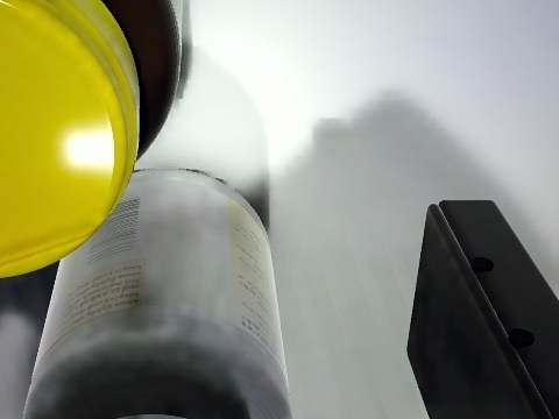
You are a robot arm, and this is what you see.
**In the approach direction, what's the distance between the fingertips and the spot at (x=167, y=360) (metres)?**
~0.038 metres

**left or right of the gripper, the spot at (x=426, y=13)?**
right

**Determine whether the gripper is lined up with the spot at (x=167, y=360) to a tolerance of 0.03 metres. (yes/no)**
no

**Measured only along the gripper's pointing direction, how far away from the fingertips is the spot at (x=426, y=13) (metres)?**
~0.111 metres

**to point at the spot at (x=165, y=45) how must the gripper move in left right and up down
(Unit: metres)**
right 0.001 metres / up 0.017 metres

